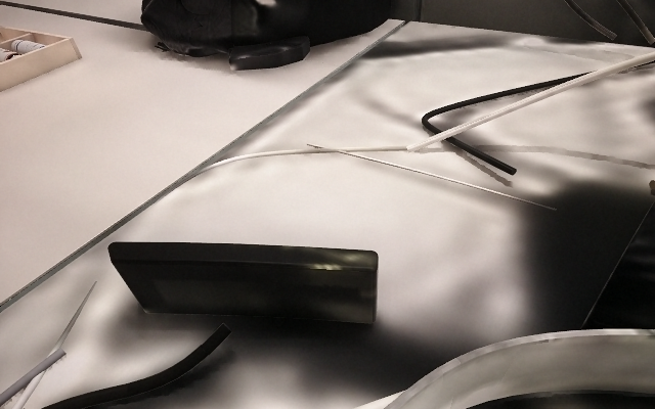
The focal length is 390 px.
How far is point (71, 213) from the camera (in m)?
0.28
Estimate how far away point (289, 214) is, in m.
0.26
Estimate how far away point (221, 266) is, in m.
0.17
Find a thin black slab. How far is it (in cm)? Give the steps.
Location: (232, 273)
Endpoints: (119, 275), (377, 286)
Size in the image = √((377 - 119)² + (286 - 275)²) = 258 px
True size ≈ 12.0 cm
Depth = focal length × true size / size in the image = 390 × 12.0 / 258 = 18.1 cm
